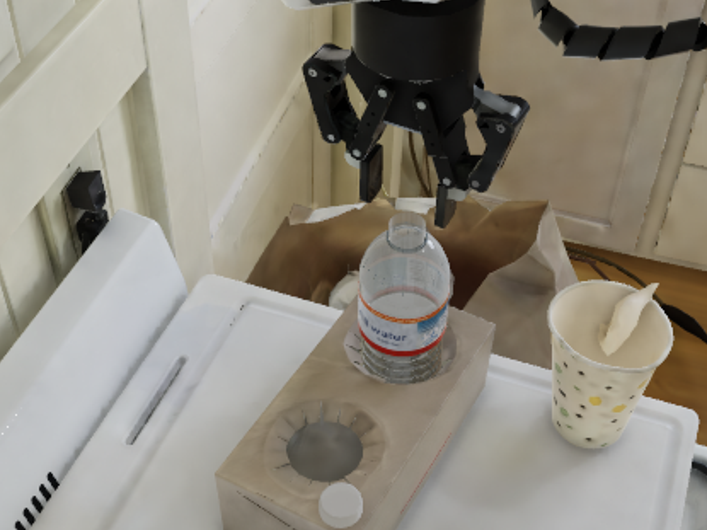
**The plug at [84, 186]: how much farther than the box at [390, 447]?
1: 4.0 cm 2: 7.5 cm 3: 14.0 cm**
3: 14.0 cm

**Which of point [133, 51] and the speckled paper cup at [605, 394] is at the front, depth-wise?
1: the speckled paper cup at [605, 394] 2: point [133, 51]**
1: the speckled paper cup at [605, 394]

**For this image, is the empty bottle at [385, 299] less than 100 cm away from the camera?
1: Yes 2: No**
1: Yes

